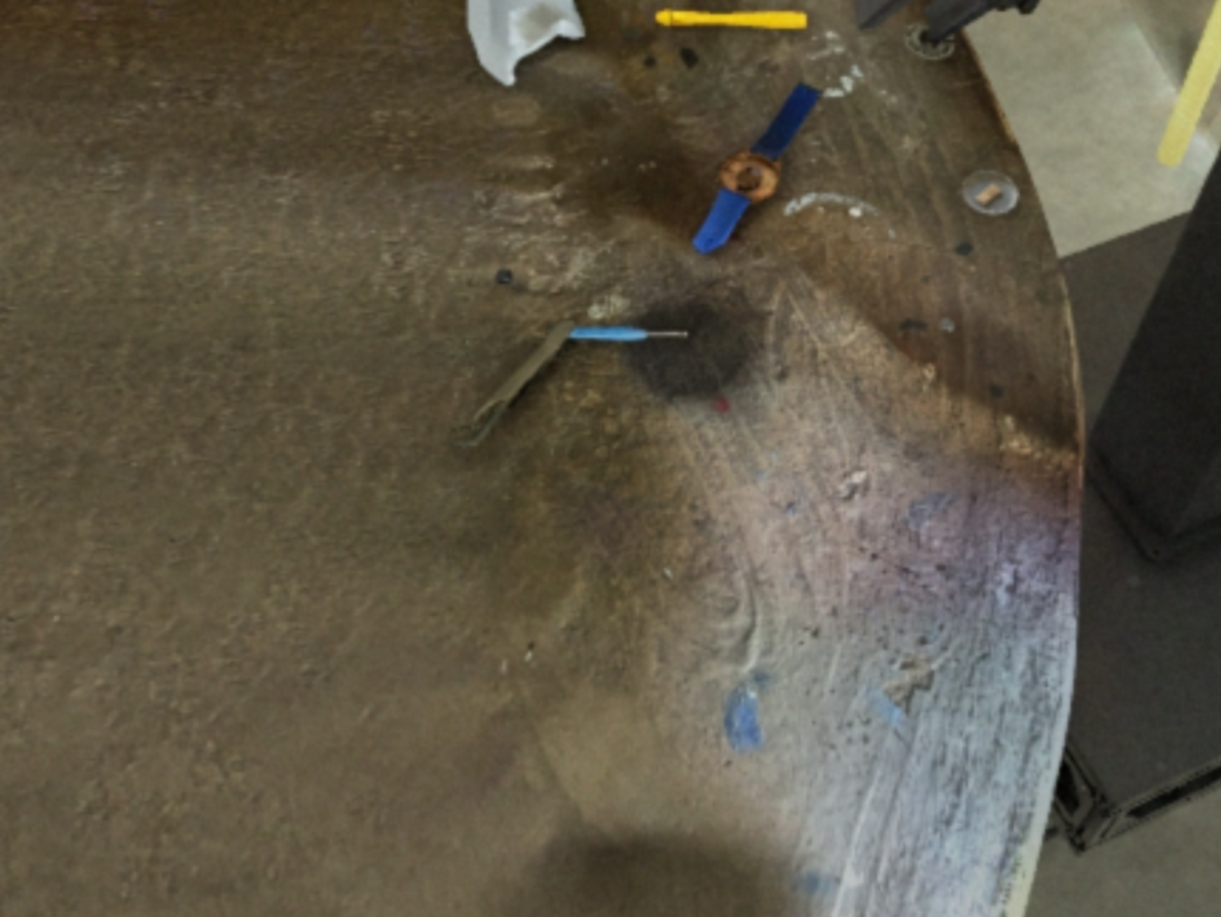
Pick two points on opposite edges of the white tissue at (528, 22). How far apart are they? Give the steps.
Physical span ≈ 7.5 cm
Opposite edges: (471, 39), (576, 9)
Span in the image = √((576 - 471)² + (39 - 9)²) = 109 px
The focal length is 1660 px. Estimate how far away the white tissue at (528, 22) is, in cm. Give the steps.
Distance = focal length · physical span / span in the image = 1660 · 7.5 / 109 = 114.2 cm
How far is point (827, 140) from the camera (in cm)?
107.6
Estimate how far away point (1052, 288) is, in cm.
102.4
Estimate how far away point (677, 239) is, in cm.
102.5
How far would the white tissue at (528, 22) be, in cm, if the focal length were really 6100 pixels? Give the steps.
Distance = focal length · physical span / span in the image = 6100 · 7.5 / 109 = 419.7 cm
